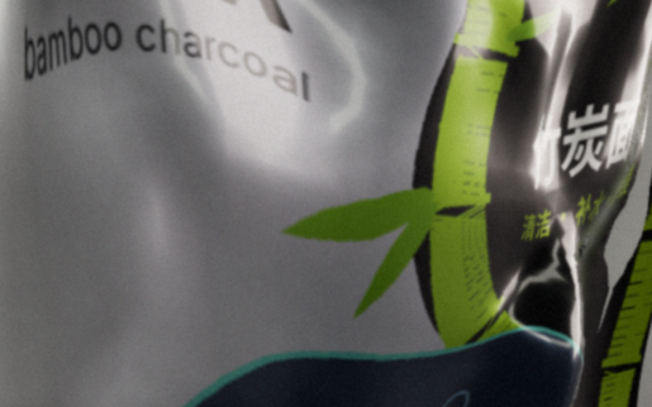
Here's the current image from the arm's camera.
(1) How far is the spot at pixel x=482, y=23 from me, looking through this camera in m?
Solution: 0.135 m.
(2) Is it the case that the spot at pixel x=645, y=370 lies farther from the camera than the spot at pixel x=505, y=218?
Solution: Yes.
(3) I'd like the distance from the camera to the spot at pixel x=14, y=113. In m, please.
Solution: 0.087 m.
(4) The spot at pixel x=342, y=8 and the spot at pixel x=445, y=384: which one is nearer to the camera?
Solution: The spot at pixel x=342, y=8.
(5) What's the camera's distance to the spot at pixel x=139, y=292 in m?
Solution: 0.099 m.
